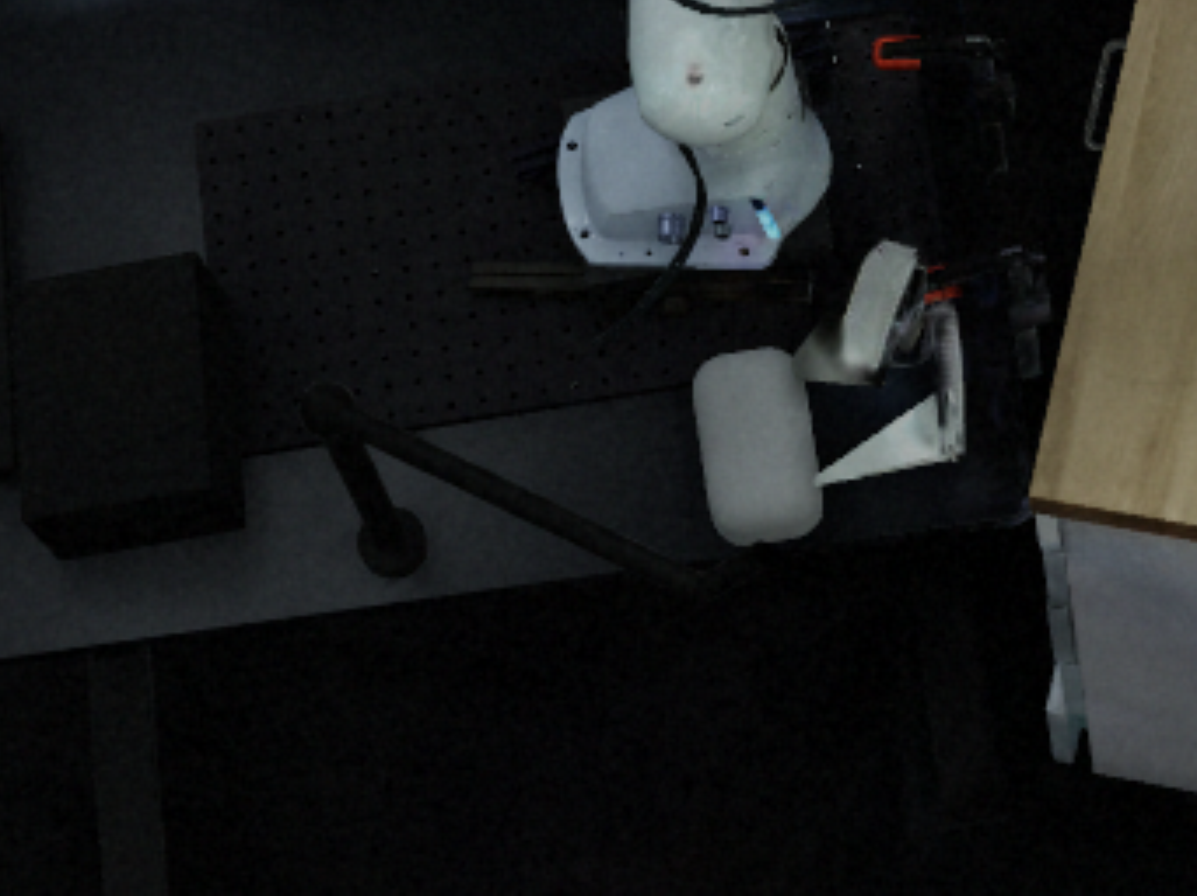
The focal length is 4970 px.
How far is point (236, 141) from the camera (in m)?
4.180
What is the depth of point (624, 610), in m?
4.901
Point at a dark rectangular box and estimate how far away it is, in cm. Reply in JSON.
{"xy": [159, 355], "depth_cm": 399.7}
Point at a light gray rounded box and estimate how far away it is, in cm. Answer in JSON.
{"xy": [768, 453], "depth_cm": 394.6}
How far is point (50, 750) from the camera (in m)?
4.898
